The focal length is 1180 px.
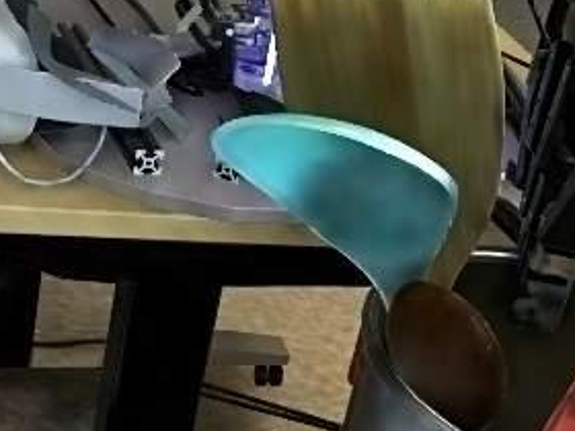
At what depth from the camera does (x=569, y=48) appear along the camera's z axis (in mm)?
425

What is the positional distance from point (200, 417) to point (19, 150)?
1.24 m

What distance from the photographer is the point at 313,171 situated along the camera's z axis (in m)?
0.31

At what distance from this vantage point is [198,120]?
1006 millimetres

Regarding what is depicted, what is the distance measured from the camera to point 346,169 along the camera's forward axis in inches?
12.15

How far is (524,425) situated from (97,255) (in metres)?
0.50

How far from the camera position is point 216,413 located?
6.923 ft

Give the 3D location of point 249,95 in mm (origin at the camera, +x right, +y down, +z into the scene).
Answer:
(-30, -97, 983)

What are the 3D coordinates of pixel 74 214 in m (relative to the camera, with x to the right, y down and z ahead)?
(-0.147, 0.000, 0.857)

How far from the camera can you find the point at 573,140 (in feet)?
1.33

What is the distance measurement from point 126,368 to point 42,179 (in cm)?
18.0

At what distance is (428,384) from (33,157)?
626 mm

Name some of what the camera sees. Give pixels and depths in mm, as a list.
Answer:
- utensil [346,187]: 316 mm
- dark spoon [454,372]: 330 mm

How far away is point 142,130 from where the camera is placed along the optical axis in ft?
3.01

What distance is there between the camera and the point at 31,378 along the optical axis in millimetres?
2108

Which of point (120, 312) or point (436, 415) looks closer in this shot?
point (436, 415)
